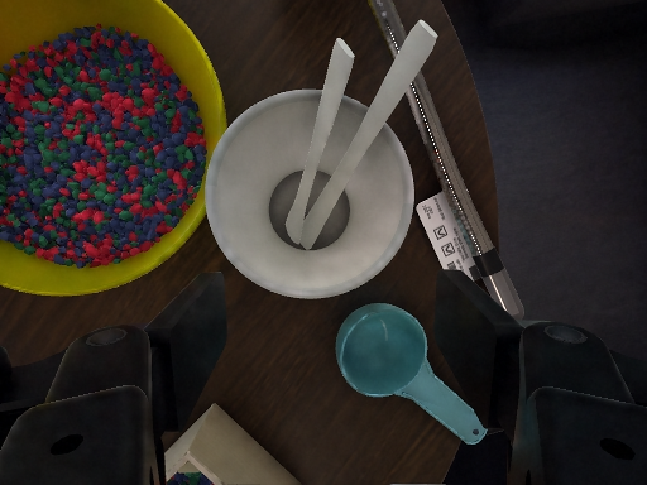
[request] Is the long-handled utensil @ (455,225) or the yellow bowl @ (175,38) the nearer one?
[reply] The yellow bowl is closer.
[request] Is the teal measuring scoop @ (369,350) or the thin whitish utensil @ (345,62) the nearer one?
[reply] The thin whitish utensil is closer.
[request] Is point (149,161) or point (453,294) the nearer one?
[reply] Point (453,294) is closer.
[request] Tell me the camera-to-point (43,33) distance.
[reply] It's about 225mm away.
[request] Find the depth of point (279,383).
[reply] 274mm.
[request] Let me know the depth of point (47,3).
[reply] It's about 212mm away.
